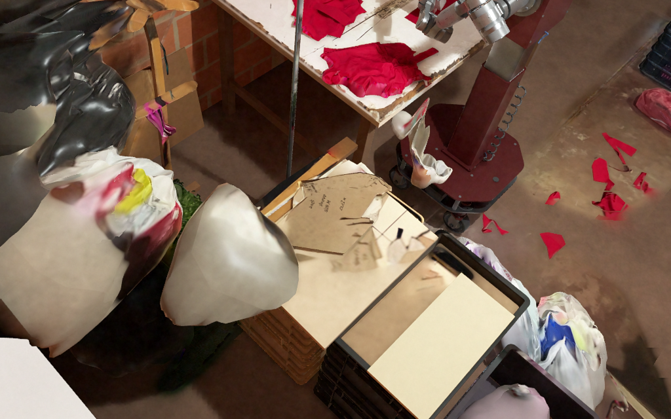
**I need to know: is the brown cardboard located at [350, 196] nearer the camera than the white crumpled scrap located at [440, 173] is?**
yes

**For this image, determine the depth of the wooden batten located at [276, 196].**
7.2 feet

**Compute the depth of the spot at [242, 245] in camera coordinates.**
6.4 feet

